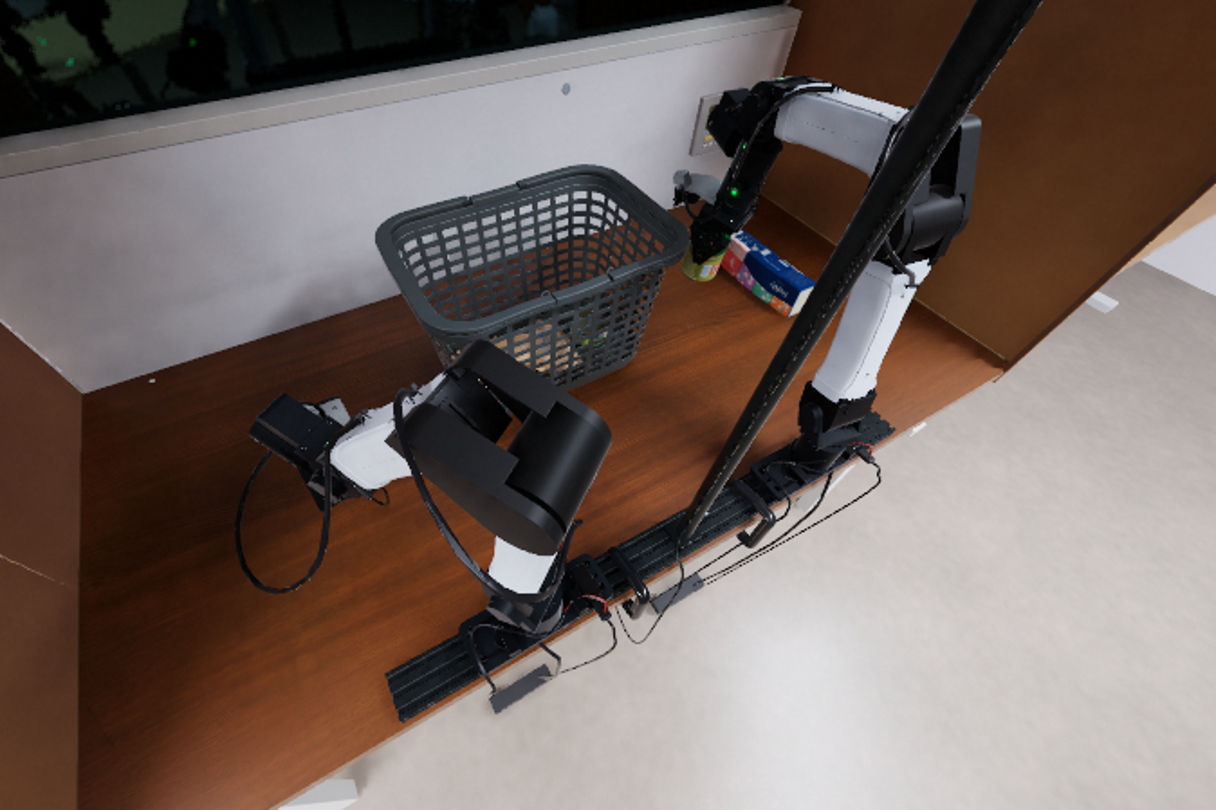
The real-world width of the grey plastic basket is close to 16.0 inches.
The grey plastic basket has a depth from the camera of 24.1 inches.
